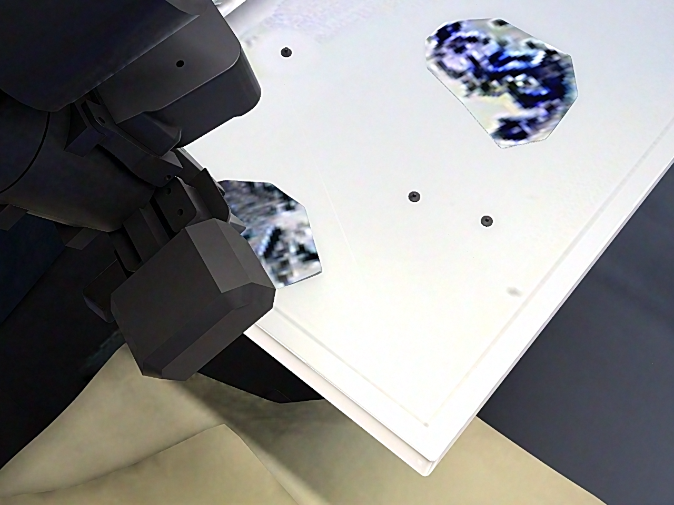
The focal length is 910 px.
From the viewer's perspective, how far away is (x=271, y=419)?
642 millimetres

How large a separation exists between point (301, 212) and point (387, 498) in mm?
231

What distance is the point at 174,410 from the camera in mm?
656

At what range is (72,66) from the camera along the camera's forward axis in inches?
10.99

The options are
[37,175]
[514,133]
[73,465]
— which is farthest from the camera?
[73,465]

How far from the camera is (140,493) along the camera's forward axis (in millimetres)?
597

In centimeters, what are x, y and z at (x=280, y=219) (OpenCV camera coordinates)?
(-3.0, -1.8, 49.3)

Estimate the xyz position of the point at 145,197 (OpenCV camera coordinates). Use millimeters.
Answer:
(-80, -23, 378)

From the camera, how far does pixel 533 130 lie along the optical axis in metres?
0.537

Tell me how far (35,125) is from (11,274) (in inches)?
38.06

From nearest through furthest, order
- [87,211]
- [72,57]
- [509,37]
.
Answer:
[72,57] < [87,211] < [509,37]

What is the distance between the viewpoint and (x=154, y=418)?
653 mm

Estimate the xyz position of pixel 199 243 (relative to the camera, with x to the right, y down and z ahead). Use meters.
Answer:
(-0.054, -0.004, 0.356)

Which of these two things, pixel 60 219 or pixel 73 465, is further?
pixel 73 465

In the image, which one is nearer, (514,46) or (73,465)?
(514,46)

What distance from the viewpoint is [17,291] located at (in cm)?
126.2

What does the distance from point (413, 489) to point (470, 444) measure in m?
0.061

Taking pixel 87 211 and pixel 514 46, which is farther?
pixel 514 46

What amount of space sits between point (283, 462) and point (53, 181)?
34.4cm

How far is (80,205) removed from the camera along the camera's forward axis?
1.174ft

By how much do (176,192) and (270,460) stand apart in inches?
11.88

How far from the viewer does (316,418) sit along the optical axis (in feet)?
2.117

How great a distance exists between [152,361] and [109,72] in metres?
0.120
